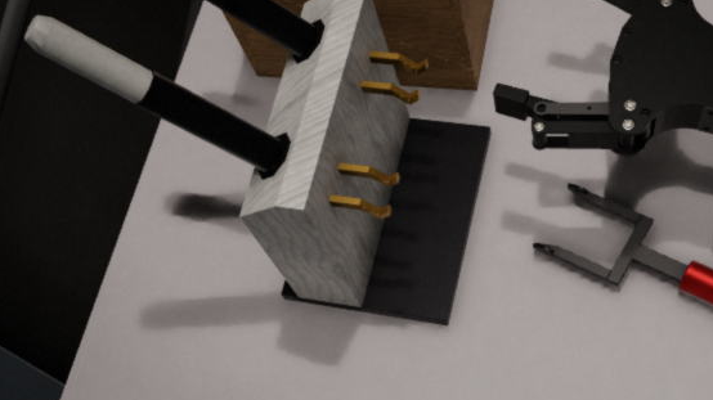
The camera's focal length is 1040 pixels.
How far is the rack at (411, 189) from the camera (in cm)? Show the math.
True span ≈ 14.7 cm
Edge pixels: (335, 307), (392, 53)
Span in the image = sqrt((392 - 335)^2 + (307 - 53)^2) = 260 px
Distance = focal length * true span / span in the image = 1040 * 14.7 / 260 = 58.8 cm
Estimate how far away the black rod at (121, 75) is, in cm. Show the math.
True span ≈ 12.5 cm
Edge pixels: (28, 26), (279, 159)
Span in the image = sqrt((279 - 28)^2 + (159 - 26)^2) = 284 px
Distance = focal length * true span / span in the image = 1040 * 12.5 / 284 = 45.8 cm
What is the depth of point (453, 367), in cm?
58.3
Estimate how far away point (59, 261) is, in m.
1.184
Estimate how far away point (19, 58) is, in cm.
108.0
